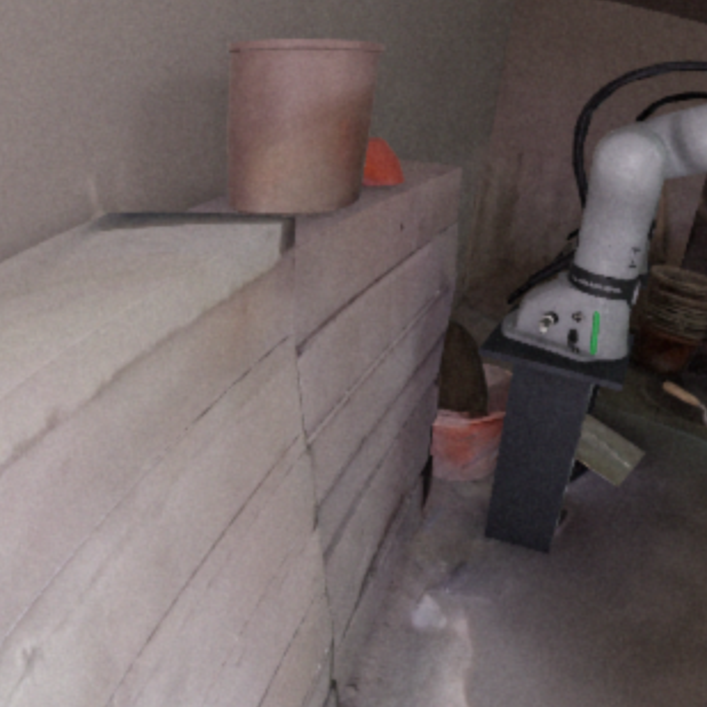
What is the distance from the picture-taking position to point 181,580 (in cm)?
42.6

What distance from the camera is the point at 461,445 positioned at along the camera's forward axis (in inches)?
52.16

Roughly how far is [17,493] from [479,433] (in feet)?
3.677

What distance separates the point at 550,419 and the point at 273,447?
645mm

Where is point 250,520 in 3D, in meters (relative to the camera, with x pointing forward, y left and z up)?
(0.519, 0.089, -0.135)

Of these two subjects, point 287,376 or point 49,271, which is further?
point 287,376

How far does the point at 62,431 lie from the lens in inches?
12.09

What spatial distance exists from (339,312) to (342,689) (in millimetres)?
587

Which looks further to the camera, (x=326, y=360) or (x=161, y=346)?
(x=326, y=360)

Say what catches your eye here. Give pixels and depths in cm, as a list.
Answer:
- pinkish-brown cylindrical container (310,104): 59.7 cm

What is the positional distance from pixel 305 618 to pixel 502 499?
0.616 m

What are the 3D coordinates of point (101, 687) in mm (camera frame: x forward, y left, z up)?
(334, 167, -186)

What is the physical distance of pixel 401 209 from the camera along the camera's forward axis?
823 mm

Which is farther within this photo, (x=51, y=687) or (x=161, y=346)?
(x=161, y=346)

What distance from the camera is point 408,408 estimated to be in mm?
1049

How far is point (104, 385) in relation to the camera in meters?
0.336

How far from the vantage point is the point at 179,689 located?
0.414m

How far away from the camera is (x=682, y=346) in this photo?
1.860 meters
